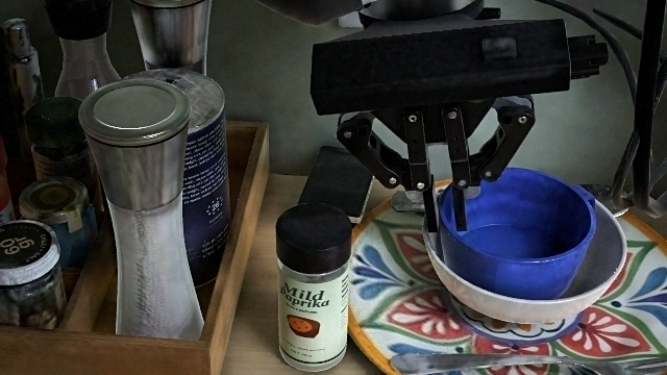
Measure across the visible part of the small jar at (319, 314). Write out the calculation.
True size: about 4.6 cm
Opposite edges: (278, 314), (348, 315)
Size in pixels = sqrt((348 - 278)^2 + (315 - 314)^2) = 70 px
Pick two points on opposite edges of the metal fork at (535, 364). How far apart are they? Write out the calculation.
True size: about 17.5 cm
Opposite edges: (391, 364), (653, 364)
Size in pixels = 653 - 391 = 262 px
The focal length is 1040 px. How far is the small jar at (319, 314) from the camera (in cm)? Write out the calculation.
Depth = focal length * true size / size in pixels = 1040 * 4.6 / 70 = 68.3 cm
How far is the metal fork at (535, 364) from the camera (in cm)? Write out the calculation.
Depth = focal length * true size / size in pixels = 1040 * 17.5 / 262 = 69.5 cm
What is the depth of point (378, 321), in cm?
72.7
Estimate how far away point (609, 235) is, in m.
0.75
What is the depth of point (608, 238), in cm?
75.4
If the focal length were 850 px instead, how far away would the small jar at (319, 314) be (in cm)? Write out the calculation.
Depth = focal length * true size / size in pixels = 850 * 4.6 / 70 = 55.9 cm
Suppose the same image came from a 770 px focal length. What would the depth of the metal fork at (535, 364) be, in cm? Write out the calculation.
Depth = focal length * true size / size in pixels = 770 * 17.5 / 262 = 51.4 cm
